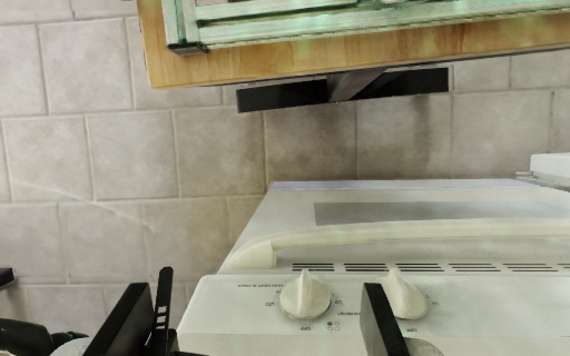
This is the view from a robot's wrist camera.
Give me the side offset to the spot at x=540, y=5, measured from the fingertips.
275 mm right.
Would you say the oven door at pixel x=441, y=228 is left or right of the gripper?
Right.
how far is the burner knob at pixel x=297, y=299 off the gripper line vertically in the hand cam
125 mm down.
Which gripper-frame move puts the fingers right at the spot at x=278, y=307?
6 mm right / 139 mm down / 142 mm forward.
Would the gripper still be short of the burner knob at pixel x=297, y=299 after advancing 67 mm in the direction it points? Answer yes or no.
Yes.
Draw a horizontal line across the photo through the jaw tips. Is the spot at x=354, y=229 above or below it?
Above.
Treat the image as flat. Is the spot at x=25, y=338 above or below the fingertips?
Below.
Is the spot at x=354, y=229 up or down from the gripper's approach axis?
Down.
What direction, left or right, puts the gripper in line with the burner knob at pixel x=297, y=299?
Right.
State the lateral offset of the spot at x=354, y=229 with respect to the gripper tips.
91 mm right.
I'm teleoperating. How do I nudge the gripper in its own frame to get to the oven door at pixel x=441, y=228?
187 mm right / 93 mm down / 214 mm forward.
